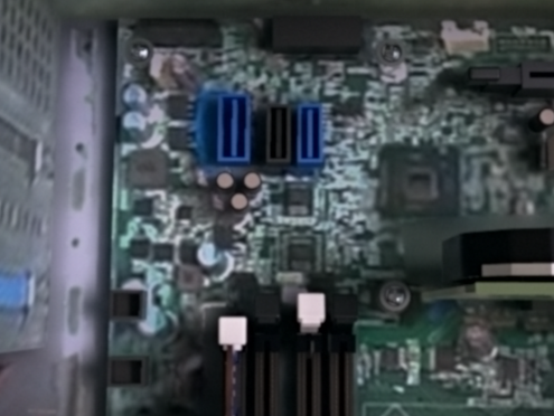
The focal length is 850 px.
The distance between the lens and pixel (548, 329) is twenty-four centimetres.
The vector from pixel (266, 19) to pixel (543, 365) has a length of thirteen centimetres.
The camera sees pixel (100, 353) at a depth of twenty-five centimetres.
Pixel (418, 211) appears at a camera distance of twenty-four centimetres.
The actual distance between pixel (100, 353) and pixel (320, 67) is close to ten centimetres.
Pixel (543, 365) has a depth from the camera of twenty-four centimetres.
